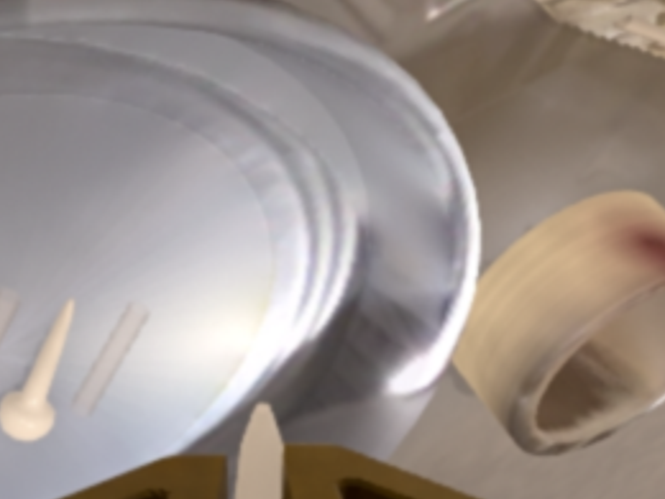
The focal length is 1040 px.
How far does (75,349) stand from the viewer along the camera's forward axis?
0.292 m

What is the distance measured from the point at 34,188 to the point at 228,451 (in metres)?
0.138

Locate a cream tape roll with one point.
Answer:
(635, 328)

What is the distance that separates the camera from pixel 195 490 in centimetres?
7.5

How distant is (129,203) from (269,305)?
6.8cm

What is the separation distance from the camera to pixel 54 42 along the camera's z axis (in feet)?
0.706

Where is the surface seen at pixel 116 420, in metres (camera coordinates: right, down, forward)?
(-0.069, 0.054, 0.323)

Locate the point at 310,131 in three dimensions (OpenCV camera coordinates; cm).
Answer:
(-0.6, -2.9, 26.7)

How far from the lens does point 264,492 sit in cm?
8.1

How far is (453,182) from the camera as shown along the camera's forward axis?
25.9cm

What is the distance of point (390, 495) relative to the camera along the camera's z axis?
0.244 feet

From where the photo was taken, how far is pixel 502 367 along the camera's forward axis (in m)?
0.367

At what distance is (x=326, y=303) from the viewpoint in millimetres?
321

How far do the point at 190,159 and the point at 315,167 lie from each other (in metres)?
0.034
